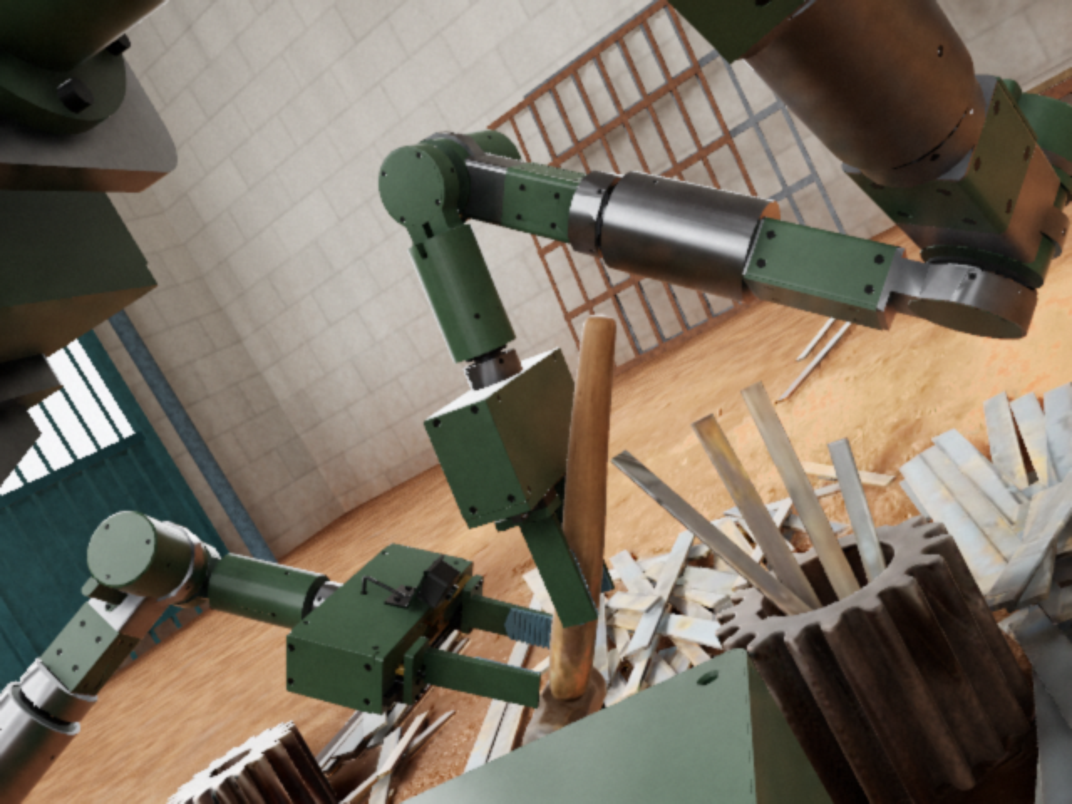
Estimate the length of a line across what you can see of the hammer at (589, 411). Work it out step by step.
Actual span ≈ 16.8 cm
Opposite edges: (581, 574), (595, 315)
Span in the image = √((595 − 581)² + (574 − 315)²) = 259 px
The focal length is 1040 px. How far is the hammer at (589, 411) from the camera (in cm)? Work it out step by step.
Depth = focal length × actual span / span in the image = 1040 × 16.8 / 259 = 67.5 cm
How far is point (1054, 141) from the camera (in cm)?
51.9
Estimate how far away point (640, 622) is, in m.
1.298
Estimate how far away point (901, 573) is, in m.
0.748
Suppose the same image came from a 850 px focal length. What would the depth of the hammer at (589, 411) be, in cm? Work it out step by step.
Depth = focal length × actual span / span in the image = 850 × 16.8 / 259 = 55.1 cm
